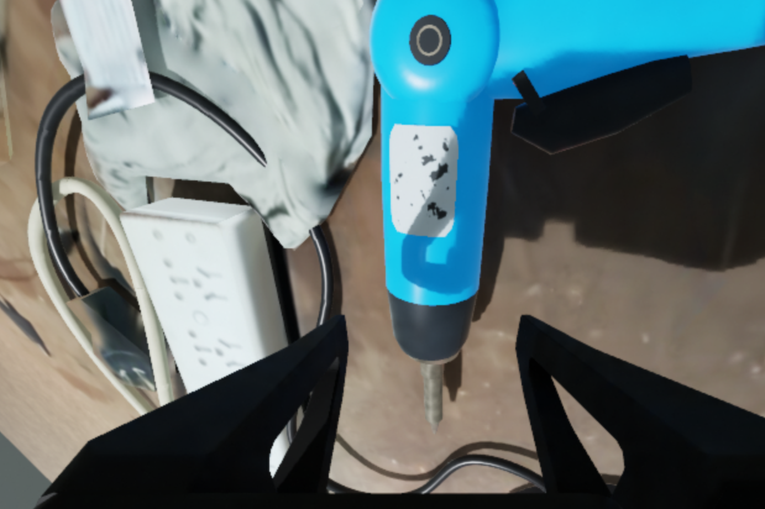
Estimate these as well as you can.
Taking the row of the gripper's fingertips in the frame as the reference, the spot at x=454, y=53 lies above it.
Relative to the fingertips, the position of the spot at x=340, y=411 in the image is lower.
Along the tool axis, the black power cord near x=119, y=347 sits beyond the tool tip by 9.4 cm.
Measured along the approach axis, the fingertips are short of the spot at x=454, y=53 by 3.1 cm.
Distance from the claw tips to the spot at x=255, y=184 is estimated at 11.6 cm.
